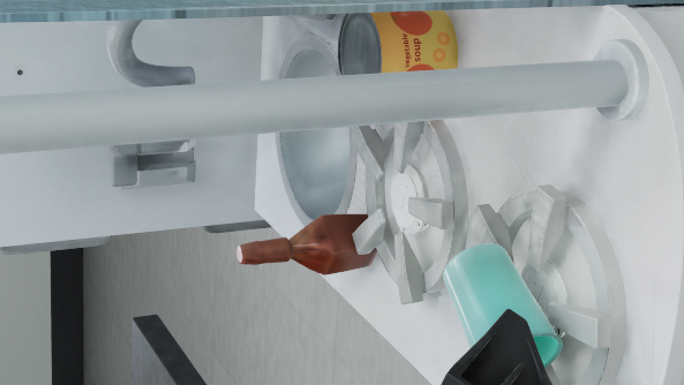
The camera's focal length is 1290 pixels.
What is the depth value of the reddish-brown bottle at (x=322, y=250)? In inches, please. 36.1
What's the camera's distance to the spot at (x=263, y=319)? In inches, please. 101.5
Which one's nearer, the spot at (x=301, y=165) or the spot at (x=643, y=349)? spot at (x=643, y=349)
Say the depth of the spot at (x=168, y=70). In inches, please. 39.0
How far is the spot at (x=295, y=70) from where the picture was taken? In inches, please. 42.1
Pick the nearer of the spot at (x=636, y=68) and the spot at (x=170, y=157). spot at (x=636, y=68)
Please determine how far apart the spot at (x=263, y=319) and the reddish-brown bottle at (x=322, y=250) are. In inches, please. 66.2
